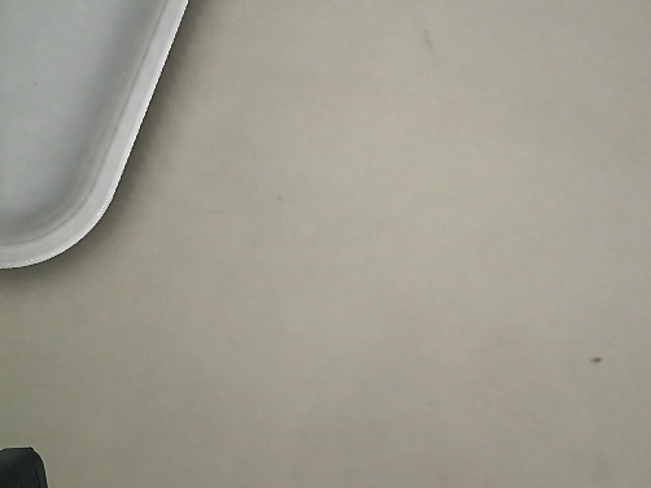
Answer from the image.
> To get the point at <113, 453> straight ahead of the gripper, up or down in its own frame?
Down.
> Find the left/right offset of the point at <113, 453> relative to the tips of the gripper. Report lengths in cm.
Left by 8 centimeters.
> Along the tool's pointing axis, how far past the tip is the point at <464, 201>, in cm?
About 16 centimeters.
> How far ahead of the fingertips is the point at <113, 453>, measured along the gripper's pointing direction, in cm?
About 12 centimeters.
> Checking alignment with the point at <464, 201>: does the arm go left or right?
Right.
